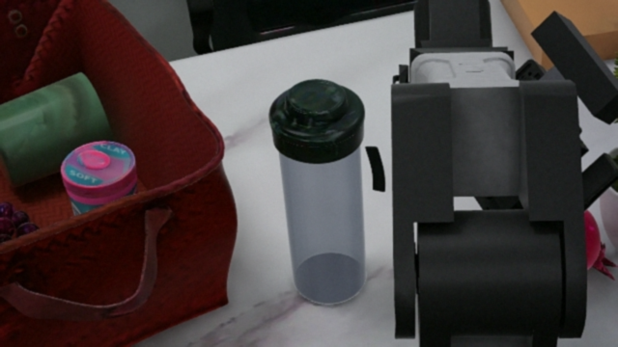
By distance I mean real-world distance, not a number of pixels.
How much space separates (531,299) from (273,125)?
18.07 inches

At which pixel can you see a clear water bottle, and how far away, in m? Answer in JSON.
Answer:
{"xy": [318, 226], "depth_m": 1.061}

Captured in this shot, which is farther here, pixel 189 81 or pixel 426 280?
pixel 189 81

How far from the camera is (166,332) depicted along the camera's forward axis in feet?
3.647

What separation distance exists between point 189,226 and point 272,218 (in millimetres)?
195

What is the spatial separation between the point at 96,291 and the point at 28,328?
2.41 inches

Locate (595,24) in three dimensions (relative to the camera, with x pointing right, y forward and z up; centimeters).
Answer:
(31.3, 137.2, 16.3)

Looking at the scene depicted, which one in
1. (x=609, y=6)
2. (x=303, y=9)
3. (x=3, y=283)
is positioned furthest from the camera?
(x=303, y=9)

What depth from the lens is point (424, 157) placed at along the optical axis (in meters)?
0.600

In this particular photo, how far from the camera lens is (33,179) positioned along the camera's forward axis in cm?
125.3

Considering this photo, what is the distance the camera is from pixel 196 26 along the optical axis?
1.745 m

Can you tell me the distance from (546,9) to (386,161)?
28.3 centimetres

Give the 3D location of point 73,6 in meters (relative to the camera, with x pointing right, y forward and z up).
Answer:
(-0.236, 1.263, 0.168)

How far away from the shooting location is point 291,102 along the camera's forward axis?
101.2 centimetres

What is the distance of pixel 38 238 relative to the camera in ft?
3.181

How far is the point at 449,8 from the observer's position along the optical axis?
0.895 meters

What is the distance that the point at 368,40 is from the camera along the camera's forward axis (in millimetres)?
1444

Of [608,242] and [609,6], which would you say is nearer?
[608,242]
